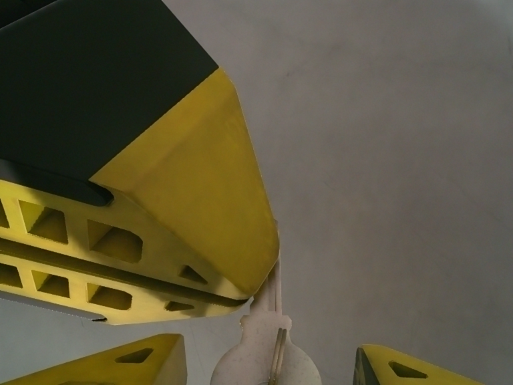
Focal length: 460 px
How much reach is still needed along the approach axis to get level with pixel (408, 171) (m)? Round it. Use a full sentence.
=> Along the gripper's pointing direction, pixel (408, 171) lies ahead of the fingertips by 0.16 metres.
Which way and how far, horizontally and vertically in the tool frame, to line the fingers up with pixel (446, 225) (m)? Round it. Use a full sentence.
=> The in-plane displacement from the gripper axis to pixel (446, 225) amounts to 0.09 metres right and 0.05 metres down.
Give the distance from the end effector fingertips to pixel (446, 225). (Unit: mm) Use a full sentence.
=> The gap between the jaw tips and pixel (446, 225) is about 172 millimetres.
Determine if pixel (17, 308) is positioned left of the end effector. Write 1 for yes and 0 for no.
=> 1
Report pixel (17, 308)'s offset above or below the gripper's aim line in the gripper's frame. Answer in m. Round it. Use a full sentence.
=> For the arm to point straight at pixel (17, 308), its up/down shift in the gripper frame is 0.14 metres down.
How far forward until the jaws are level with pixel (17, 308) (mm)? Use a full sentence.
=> The along-axis distance from the fingertips to pixel (17, 308) works out to 168 millimetres.
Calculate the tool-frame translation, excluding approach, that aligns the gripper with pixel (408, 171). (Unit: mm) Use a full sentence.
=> To line the gripper up with pixel (408, 171) in its own frame, it should move 70 millimetres right and 26 millimetres down.
